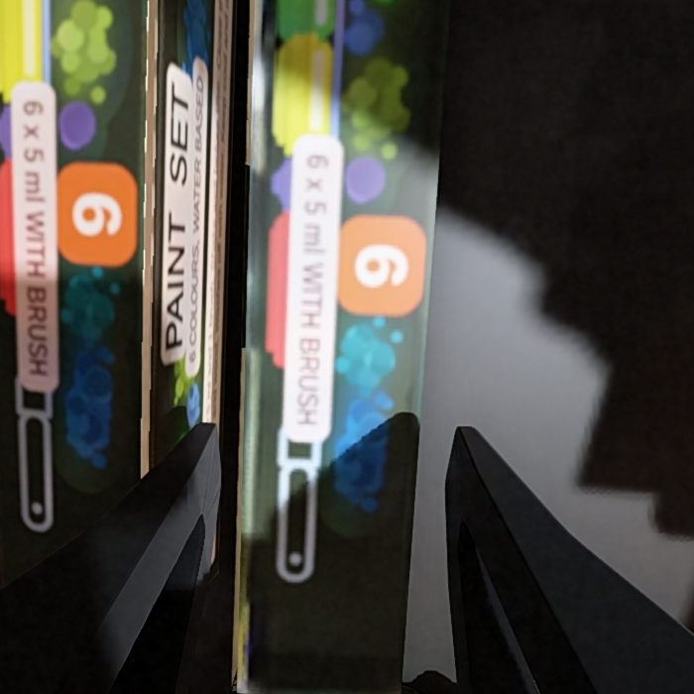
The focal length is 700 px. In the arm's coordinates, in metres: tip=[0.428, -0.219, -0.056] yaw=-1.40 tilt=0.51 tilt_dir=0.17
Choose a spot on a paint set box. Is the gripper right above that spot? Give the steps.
Paint set box: pixel (370, 151)
Going straight down, the gripper lands at: (333, 430)
Error right in the image ≈ 0.004 m
Error up in the image ≈ 0.050 m
Image right, in the arm's axes = (cos(yaw), sin(yaw)) = (cos(-1.40), sin(-1.40)) = (0.170, -0.985)
Image up, in the arm's axes = (-sin(yaw), cos(yaw)) = (0.985, 0.170)
Move = error right × image right + error up × image up = 0.004 × (0.170, -0.985) + 0.050 × (0.985, 0.170) = (0.050, 0.005) m
New position = tip + move = (0.428, -0.219) + (0.050, 0.005) = (0.478, -0.214) m
Length of the move = √(0.050² + 0.005²) = 0.050 m
Lined up (within 0.02 m)? 0.050 ≥ 0.02, so no
